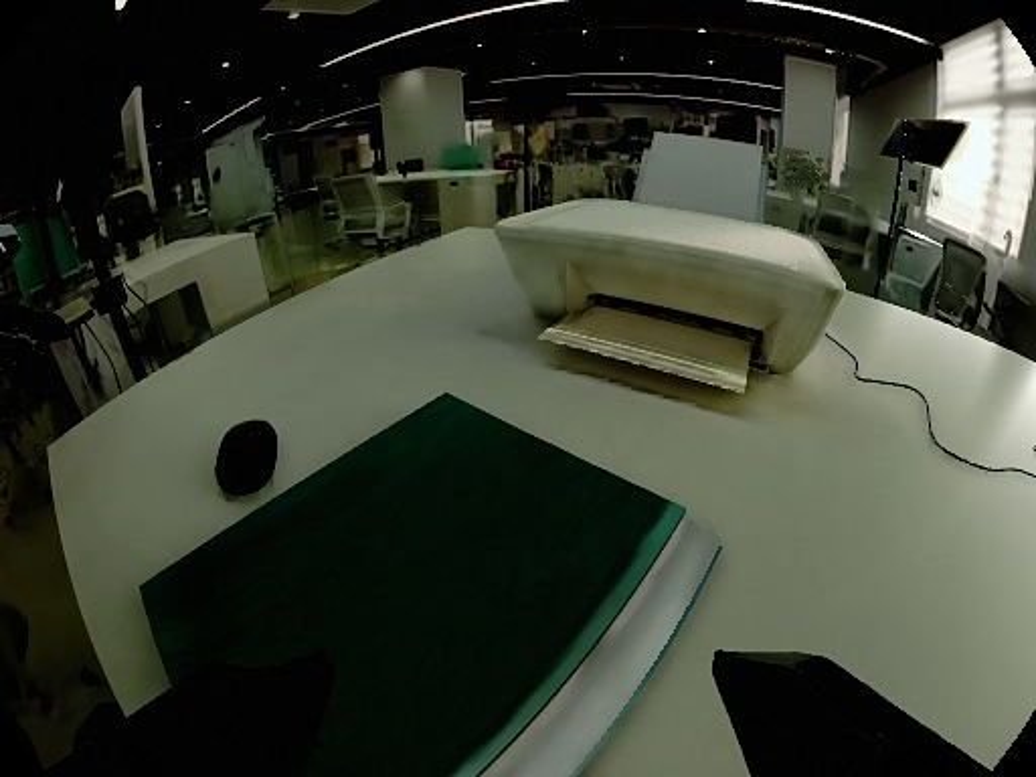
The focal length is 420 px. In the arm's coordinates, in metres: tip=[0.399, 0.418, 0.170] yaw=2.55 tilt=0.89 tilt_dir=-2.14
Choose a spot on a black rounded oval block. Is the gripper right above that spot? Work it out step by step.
Black rounded oval block: pixel (253, 458)
Where the gripper would land: (526, 758)
Error right in the image ~ -0.241 m
Error up in the image ~ 0.208 m
Image right, in the arm's axes = (cos(yaw), sin(yaw)) = (cos(2.55), sin(2.55)) = (-0.830, 0.558)
Image up, in the arm's axes = (-sin(yaw), cos(yaw)) = (-0.558, -0.830)
Move = error right * image right + error up * image up = -0.241 * (-0.830, 0.558) + 0.208 * (-0.558, -0.830) = (0.084, -0.307) m
Target = tip + move = (0.399, 0.418) + (0.084, -0.307) = (0.483, 0.111) m
Distance to move = sqrt(0.084**2 + (-0.307)**2) = 0.318 m
Lined up (within 0.02 m)? 0.318 >= 0.02, so no
